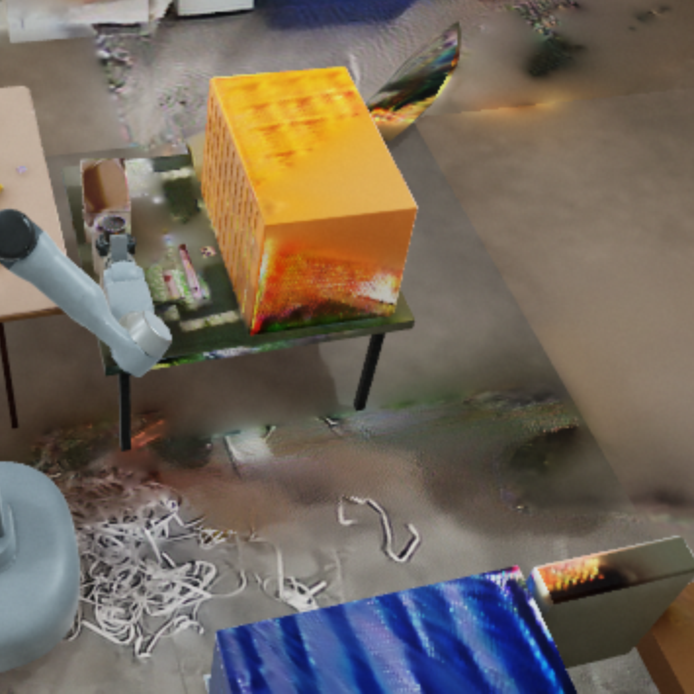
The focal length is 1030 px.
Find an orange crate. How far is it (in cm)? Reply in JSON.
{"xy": [292, 157], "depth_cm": 281.8}
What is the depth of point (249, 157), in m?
2.803
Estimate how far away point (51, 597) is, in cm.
265.5
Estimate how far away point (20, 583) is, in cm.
265.8
